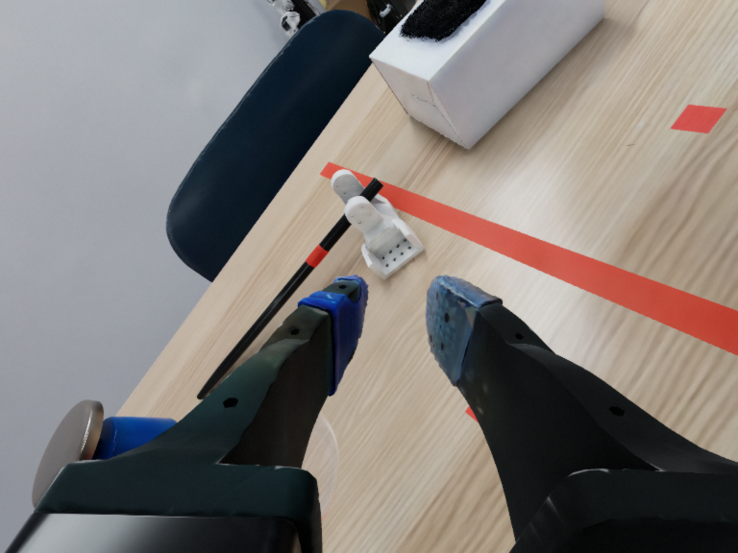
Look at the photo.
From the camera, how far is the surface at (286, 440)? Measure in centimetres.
about 7 centimetres
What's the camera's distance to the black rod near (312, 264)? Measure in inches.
about 13 inches
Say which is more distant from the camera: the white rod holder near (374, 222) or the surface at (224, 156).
the surface at (224, 156)
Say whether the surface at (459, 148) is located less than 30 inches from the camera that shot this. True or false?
true
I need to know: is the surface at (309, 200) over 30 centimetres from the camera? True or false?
true
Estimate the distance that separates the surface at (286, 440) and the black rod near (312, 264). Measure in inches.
about 11 inches
